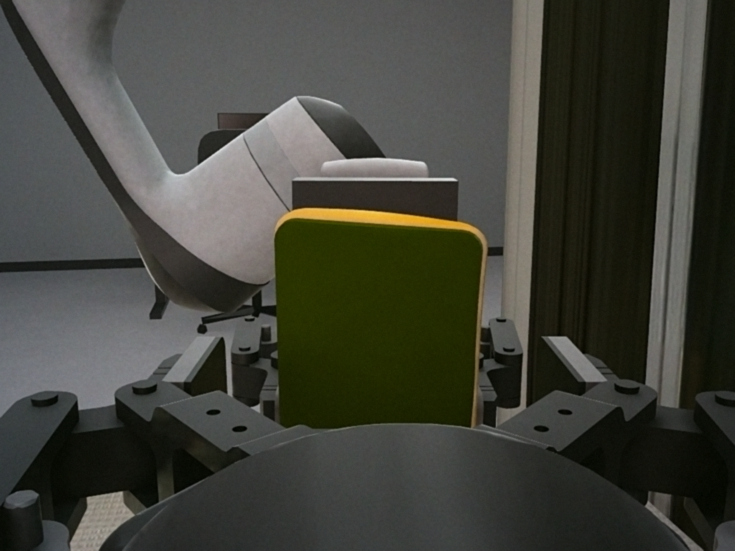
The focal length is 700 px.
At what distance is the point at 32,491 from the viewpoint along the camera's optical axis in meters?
0.106

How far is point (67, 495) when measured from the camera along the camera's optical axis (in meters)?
0.139

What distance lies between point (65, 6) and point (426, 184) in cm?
23.9

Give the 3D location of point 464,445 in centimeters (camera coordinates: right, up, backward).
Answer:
(0.9, -1.6, -6.5)

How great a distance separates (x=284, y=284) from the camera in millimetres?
229

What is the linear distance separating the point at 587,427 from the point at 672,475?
0.124ft

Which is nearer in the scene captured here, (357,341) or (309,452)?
(309,452)

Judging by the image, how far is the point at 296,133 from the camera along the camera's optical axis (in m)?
0.453

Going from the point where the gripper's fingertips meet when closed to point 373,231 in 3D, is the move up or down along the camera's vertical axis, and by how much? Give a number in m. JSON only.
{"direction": "up", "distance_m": 0.039}

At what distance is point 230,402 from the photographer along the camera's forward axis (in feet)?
0.417

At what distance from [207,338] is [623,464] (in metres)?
0.105

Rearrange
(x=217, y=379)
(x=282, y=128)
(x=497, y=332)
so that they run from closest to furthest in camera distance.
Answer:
(x=217, y=379)
(x=497, y=332)
(x=282, y=128)

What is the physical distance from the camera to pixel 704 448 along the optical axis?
138 millimetres

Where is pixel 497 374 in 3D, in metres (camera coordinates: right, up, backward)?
(0.054, -0.041, -0.293)

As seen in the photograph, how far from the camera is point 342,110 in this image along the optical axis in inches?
18.55

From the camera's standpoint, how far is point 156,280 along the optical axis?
478mm

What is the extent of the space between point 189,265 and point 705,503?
0.376m

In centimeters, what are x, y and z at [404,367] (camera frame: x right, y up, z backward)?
(1.2, -3.1, -23.4)

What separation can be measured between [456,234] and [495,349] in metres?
0.092

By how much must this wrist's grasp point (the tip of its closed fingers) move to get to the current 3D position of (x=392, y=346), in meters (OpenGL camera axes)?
(0.005, 0.001, -0.035)

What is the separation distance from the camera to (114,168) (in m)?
0.456

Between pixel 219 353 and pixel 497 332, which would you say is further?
pixel 497 332

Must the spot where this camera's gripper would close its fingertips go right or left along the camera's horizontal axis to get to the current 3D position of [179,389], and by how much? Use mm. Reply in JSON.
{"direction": "left", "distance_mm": 43}

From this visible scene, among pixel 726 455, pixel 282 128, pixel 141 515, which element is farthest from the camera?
pixel 282 128

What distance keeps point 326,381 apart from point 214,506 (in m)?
0.174

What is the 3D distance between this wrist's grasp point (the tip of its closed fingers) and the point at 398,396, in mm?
42

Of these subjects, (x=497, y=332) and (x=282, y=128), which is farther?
(x=282, y=128)
